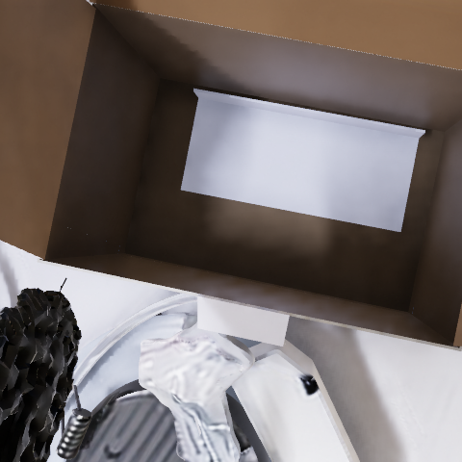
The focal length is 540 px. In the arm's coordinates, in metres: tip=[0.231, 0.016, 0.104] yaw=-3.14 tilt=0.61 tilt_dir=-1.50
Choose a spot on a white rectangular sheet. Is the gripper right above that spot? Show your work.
White rectangular sheet: pixel (275, 140)
Going straight down, the gripper lands at: (293, 277)
Error right in the image ≈ -0.008 m
Error up in the image ≈ 0.055 m
Image right, in the arm's axes = (cos(yaw), sin(yaw)) = (cos(-3.14), sin(-3.14)) = (-1.000, -0.002)
Image up, in the arm's axes = (-sin(yaw), cos(yaw)) = (0.002, -1.000)
Move = error right × image right + error up × image up = -0.008 × (-1.000, -0.002) + 0.055 × (0.002, -1.000) = (0.008, -0.055) m
Goal = tip + move = (0.231, 0.016) + (0.008, -0.055) = (0.239, -0.039) m
Length of the move = √(0.008² + (-0.055)²) = 0.056 m
Lined up (within 0.02 m)? 0.056 ≥ 0.02, so no
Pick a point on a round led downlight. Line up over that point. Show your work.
Round led downlight: pixel (173, 298)
Going straight down, the gripper lands at: (293, 277)
Error right in the image ≈ -0.044 m
Error up in the image ≈ -0.008 m
Image right, in the arm's axes = (cos(yaw), sin(yaw)) = (cos(-3.14), sin(-3.14)) = (-1.000, -0.002)
Image up, in the arm's axes = (-sin(yaw), cos(yaw)) = (0.002, -1.000)
Move = error right × image right + error up × image up = -0.044 × (-1.000, -0.002) + (-0.008) × (0.002, -1.000) = (0.044, 0.008) m
Goal = tip + move = (0.231, 0.016) + (0.044, 0.008) = (0.275, 0.024) m
Length of the move = √(0.044² + 0.008²) = 0.045 m
Lined up before the move (within 0.02 m)? 0.045 ≥ 0.02, so no
